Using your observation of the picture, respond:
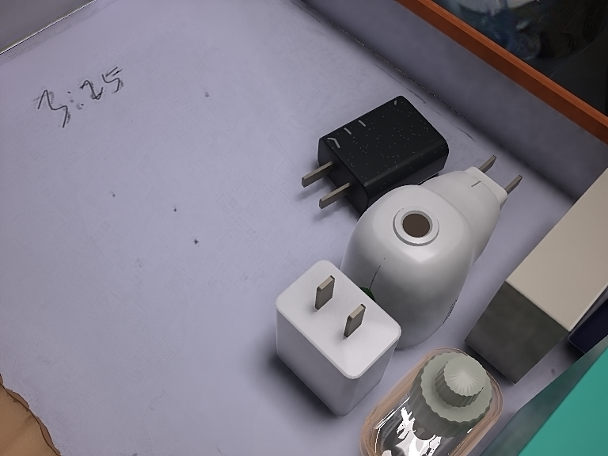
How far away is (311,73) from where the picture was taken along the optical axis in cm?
31.3

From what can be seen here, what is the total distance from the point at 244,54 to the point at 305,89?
36 millimetres

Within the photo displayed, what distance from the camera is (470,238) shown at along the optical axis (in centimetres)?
21.3

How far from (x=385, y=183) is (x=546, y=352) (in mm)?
87

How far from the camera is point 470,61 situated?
0.277m

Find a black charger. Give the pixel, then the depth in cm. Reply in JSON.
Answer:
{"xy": [413, 144], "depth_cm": 26.8}

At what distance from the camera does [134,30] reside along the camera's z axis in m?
0.323

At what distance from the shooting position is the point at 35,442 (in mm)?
231

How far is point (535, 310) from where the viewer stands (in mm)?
201

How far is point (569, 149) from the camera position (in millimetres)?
267

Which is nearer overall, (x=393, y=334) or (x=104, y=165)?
(x=393, y=334)

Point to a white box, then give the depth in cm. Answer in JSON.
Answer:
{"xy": [582, 238], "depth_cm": 21.1}

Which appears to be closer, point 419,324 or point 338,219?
point 419,324

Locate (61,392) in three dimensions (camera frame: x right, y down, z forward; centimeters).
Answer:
(-8.6, 5.8, 23.7)

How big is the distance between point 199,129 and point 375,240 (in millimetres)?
119

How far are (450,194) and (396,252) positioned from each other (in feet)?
0.113

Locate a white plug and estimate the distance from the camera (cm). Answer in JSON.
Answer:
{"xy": [403, 271], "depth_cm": 20.5}

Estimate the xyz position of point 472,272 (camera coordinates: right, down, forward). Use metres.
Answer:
(0.066, 0.018, 0.264)

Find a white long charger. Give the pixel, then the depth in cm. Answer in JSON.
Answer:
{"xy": [361, 349], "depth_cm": 19.8}

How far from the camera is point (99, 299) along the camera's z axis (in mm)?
254

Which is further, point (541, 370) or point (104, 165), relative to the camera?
point (104, 165)
